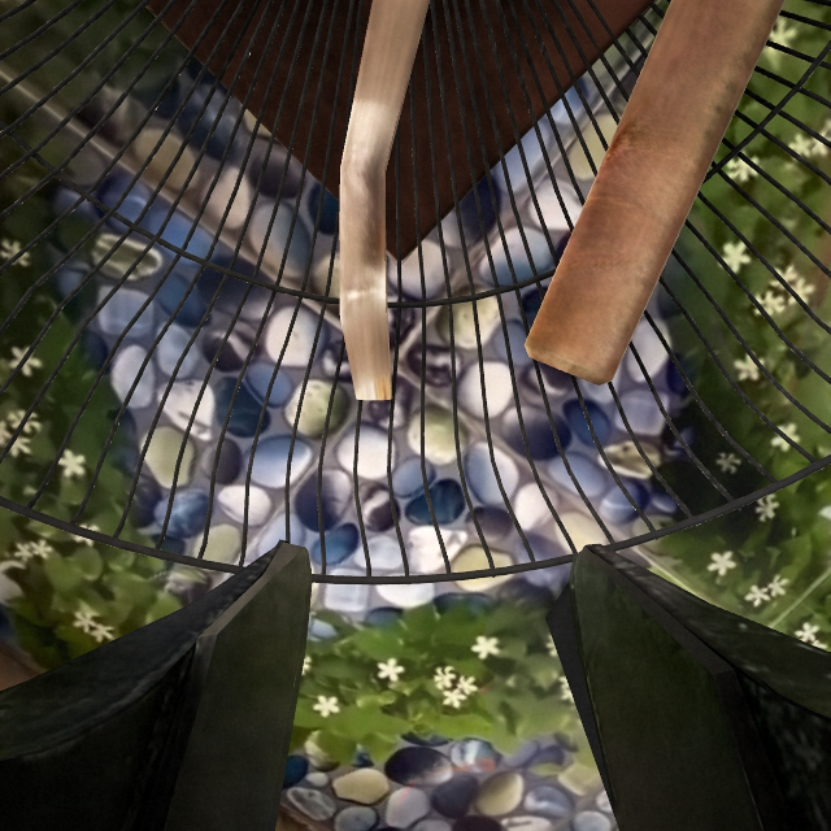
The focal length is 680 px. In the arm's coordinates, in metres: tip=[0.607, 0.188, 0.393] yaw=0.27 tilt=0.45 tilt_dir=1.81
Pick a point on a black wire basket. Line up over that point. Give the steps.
Black wire basket: at (85, 196)
Going straight down, the gripper lands at: (412, 288)
Error right in the image ≈ -0.112 m
Error up in the image ≈ 0.059 m
Image right, in the arm's axes = (cos(yaw), sin(yaw)) = (cos(0.27), sin(0.27)) = (0.964, 0.267)
Image up, in the arm's axes = (-sin(yaw), cos(yaw)) = (-0.267, 0.964)
Move = error right * image right + error up * image up = -0.112 * (0.964, 0.267) + 0.059 * (-0.267, 0.964) = (-0.124, 0.027) m
Goal = tip + move = (0.607, 0.188) + (-0.124, 0.027) = (0.483, 0.215) m
Distance to move = sqrt((-0.124)^2 + 0.027^2) = 0.127 m
Lined up before moving (within 0.02 m)? 0.127 >= 0.02, so no
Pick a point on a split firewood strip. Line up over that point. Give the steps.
Split firewood strip: at (365, 162)
Going straight down, the gripper lands at: (412, 288)
Error right in the image ≈ -0.017 m
Error up in the image ≈ 0.069 m
Image right, in the arm's axes = (cos(yaw), sin(yaw)) = (cos(0.27), sin(0.27)) = (0.964, 0.267)
Image up, in the arm's axes = (-sin(yaw), cos(yaw)) = (-0.267, 0.964)
Move = error right * image right + error up * image up = -0.017 * (0.964, 0.267) + 0.069 * (-0.267, 0.964) = (-0.035, 0.062) m
Goal = tip + move = (0.607, 0.188) + (-0.035, 0.062) = (0.572, 0.250) m
Distance to move = sqrt((-0.035)^2 + 0.062^2) = 0.071 m
Lined up before moving (within 0.02 m)? 0.071 >= 0.02, so no
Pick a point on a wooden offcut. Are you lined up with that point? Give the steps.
Wooden offcut: at (732, 35)
Going straight down, the gripper lands at: (412, 288)
Error right in the image ≈ 0.087 m
Error up in the image ≈ 0.102 m
Image right, in the arm's axes = (cos(yaw), sin(yaw)) = (cos(0.27), sin(0.27)) = (0.964, 0.267)
Image up, in the arm's axes = (-sin(yaw), cos(yaw)) = (-0.267, 0.964)
Move = error right * image right + error up * image up = 0.087 * (0.964, 0.267) + 0.102 * (-0.267, 0.964) = (0.057, 0.122) m
Goal = tip + move = (0.607, 0.188) + (0.057, 0.122) = (0.664, 0.310) m
Distance to move = sqrt(0.057^2 + 0.122^2) = 0.135 m
Lined up (within 0.02 m)? 0.135 >= 0.02, so no
